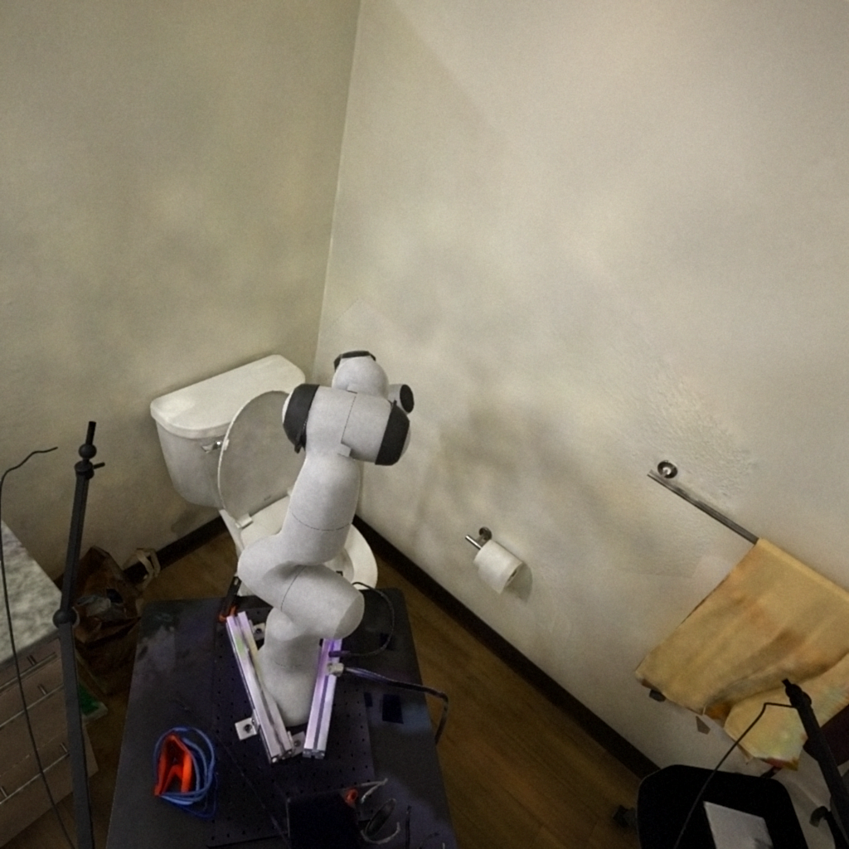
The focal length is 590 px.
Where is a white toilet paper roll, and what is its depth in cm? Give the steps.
Position in the image: (490, 567)
Edge pixels: (478, 552), (512, 579)
Size in pixels = sqrt((512 - 478)^2 + (579 - 552)^2) = 43 px
Real size: about 15.0 cm
Depth = focal length * real size / size in pixels = 590 * 15.0 / 43 = 205.8 cm
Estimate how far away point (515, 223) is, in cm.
152.8
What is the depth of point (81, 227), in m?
1.316
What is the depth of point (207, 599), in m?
1.365
